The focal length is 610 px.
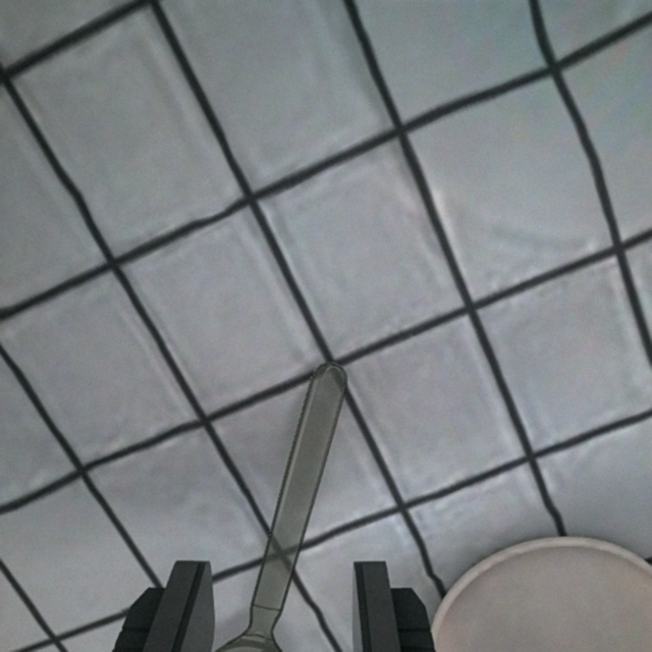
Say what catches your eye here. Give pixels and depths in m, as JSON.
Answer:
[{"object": "clear spoon", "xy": [284, 559], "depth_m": 0.167}]

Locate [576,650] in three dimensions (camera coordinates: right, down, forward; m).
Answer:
(0.059, 0.076, 0.143)

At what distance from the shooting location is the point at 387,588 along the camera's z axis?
0.390ft

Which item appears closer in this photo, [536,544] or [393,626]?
[393,626]

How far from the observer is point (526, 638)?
15.1cm

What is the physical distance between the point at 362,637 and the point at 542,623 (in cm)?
6.7

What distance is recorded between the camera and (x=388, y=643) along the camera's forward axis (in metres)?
0.107

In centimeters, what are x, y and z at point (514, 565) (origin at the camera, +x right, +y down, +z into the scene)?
(5.3, 6.7, 16.8)

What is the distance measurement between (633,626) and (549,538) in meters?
0.029

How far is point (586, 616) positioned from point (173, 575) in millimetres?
101

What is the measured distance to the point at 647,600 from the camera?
15.8 cm

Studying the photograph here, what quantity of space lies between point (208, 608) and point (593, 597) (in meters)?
0.097

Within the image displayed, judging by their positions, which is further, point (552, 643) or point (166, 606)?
point (552, 643)

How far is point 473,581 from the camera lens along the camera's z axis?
174 millimetres

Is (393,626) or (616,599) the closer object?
(393,626)

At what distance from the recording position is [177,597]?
11.7 centimetres

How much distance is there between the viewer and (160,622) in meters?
0.111

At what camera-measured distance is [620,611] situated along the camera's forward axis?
0.151 metres
